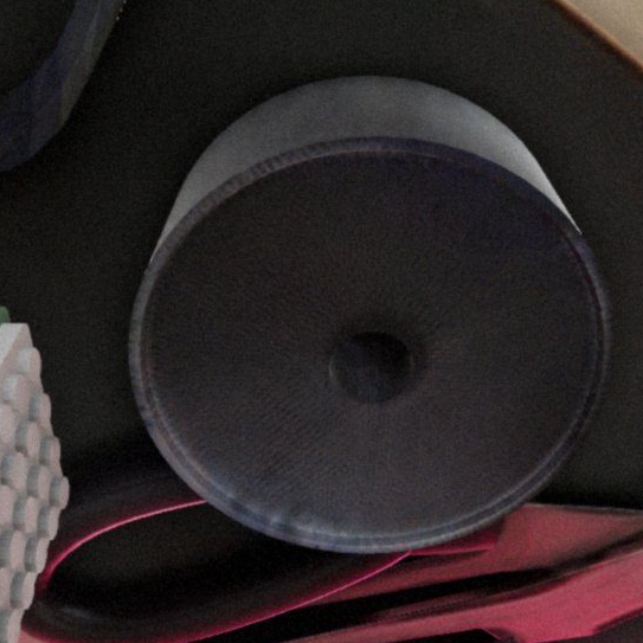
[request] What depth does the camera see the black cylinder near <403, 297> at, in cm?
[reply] 9.0 cm
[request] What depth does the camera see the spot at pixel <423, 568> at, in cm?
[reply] 13.1 cm
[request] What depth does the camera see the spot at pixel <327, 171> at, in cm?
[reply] 8.3 cm
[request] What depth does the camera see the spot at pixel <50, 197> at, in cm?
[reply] 10.9 cm
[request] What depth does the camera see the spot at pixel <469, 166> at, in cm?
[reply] 8.2 cm
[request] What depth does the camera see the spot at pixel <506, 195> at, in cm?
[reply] 8.4 cm
